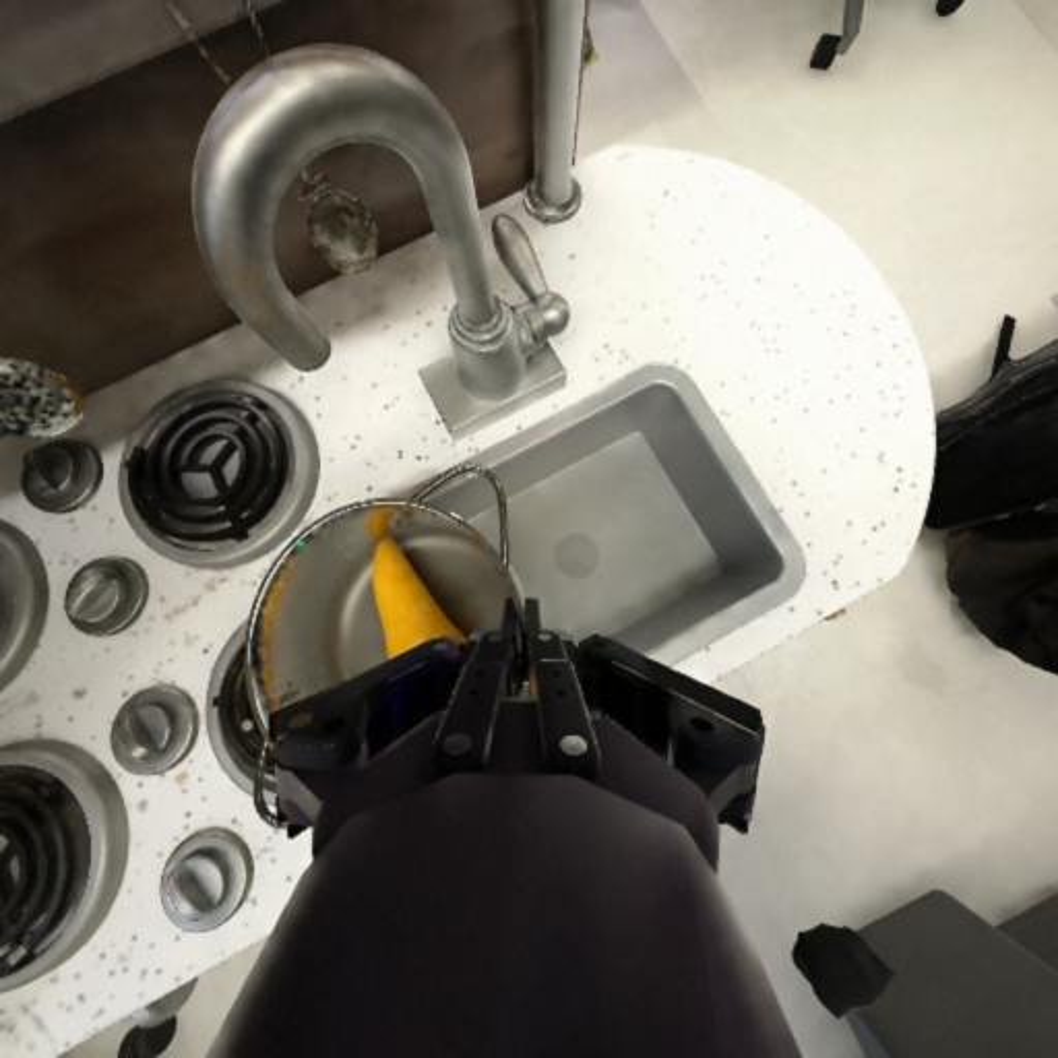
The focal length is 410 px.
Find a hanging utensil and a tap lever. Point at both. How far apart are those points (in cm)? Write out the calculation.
Hanging utensil: pixel (356, 244), depth ≈ 23.8 cm
Tap lever: pixel (525, 271), depth ≈ 24.8 cm
Offset across the image ≈ 9.9 cm
Depth offset = 24.8 - 23.8 = 1.0 cm
Distance = sqrt(offset across the image^2 + depth offset^2) = sqrt(9.9^2 + 1.0^2) = 10.0 cm
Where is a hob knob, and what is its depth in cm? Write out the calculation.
Pixel: (197, 893)
Edges: (177, 864), (218, 905)
Span in the image = sqrt((218 - 177)^2 + (905 - 864)^2) = 58 px
Real span ≈ 3.4 cm
Depth = focal length * real span / span in the image = 410 * 3.4 / 58 = 24.0 cm
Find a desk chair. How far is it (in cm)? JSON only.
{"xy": [852, 23], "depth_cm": 92.6}
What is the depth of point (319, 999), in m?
0.04
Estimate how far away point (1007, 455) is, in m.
0.66
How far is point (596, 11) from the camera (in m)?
1.06
